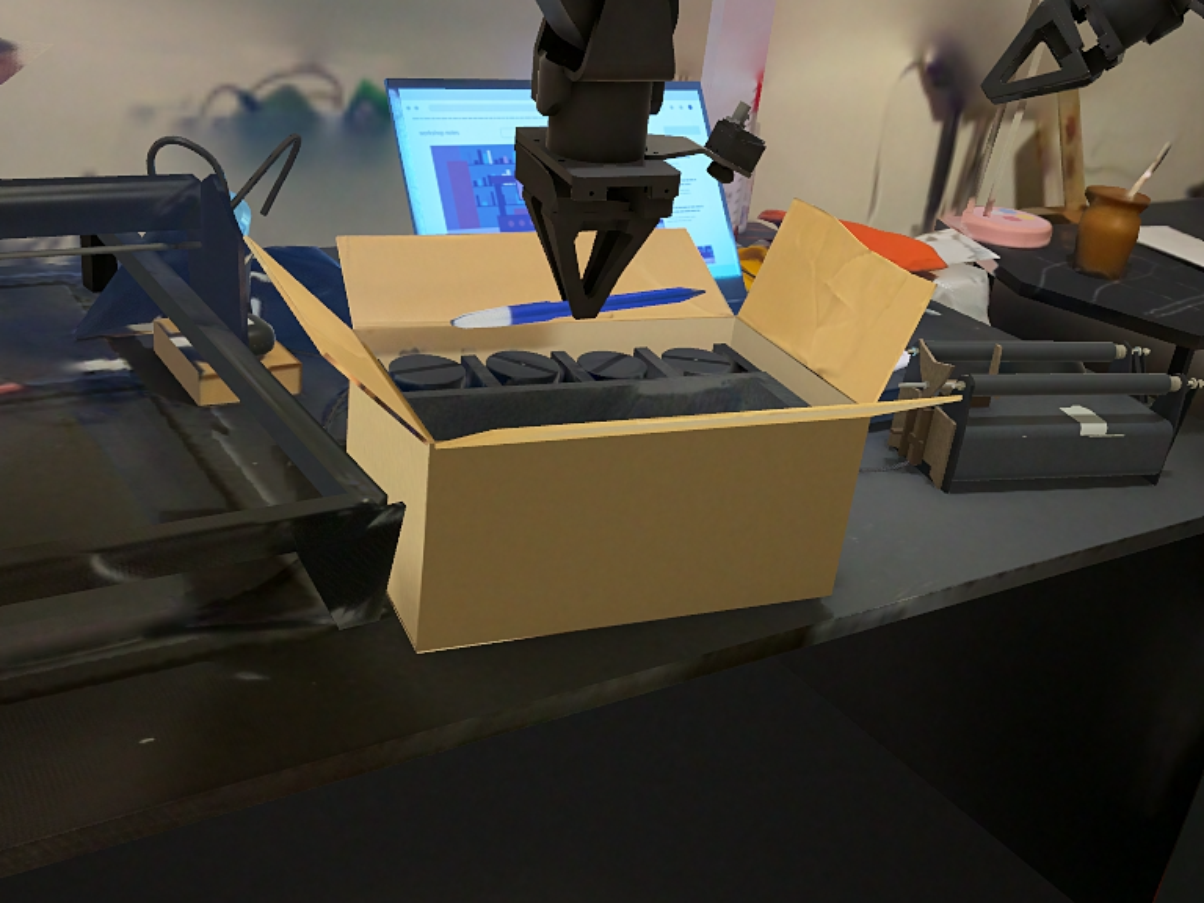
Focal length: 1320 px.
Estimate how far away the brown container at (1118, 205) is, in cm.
158.8
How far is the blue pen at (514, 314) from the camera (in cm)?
80.7
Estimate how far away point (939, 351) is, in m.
1.07
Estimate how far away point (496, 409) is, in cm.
83.2
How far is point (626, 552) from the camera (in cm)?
78.7
